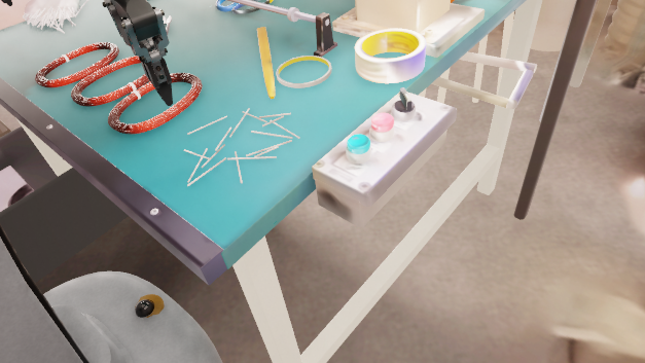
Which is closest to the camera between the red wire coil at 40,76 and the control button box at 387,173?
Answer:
The control button box.
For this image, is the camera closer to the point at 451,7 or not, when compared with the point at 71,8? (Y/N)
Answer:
Y.
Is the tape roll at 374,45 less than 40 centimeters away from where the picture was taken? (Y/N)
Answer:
N.
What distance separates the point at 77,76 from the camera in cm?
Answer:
69.5 centimeters.
